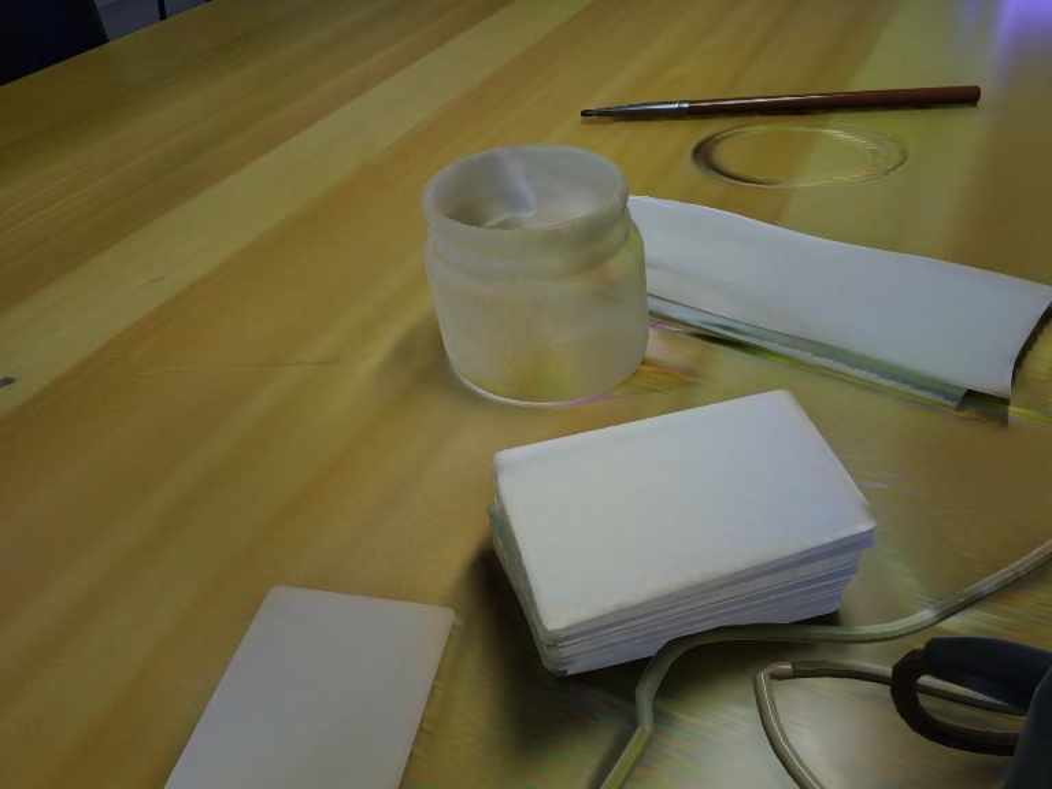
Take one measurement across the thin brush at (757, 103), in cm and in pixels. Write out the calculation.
Physical size ≈ 15.1 cm
Endpoints: (580, 112), (980, 93)
Size in the image = √((980 − 580)² + (112 − 93)²) = 400 px
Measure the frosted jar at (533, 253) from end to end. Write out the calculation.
Physical size ≈ 6.7 cm
Endpoints: (527, 144), (543, 402)
Size in the image = √((543 − 527)² + (402 − 144)²) = 258 px
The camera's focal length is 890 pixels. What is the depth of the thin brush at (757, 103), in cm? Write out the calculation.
Depth = focal length × physical size / size in the image = 890 × 15.1 / 400 = 33.6 cm
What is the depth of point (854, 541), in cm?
15.1
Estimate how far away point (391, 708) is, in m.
0.153
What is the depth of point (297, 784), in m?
0.144
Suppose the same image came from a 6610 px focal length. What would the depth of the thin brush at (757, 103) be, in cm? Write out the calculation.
Depth = focal length × physical size / size in the image = 6610 × 15.1 / 400 = 249.5 cm
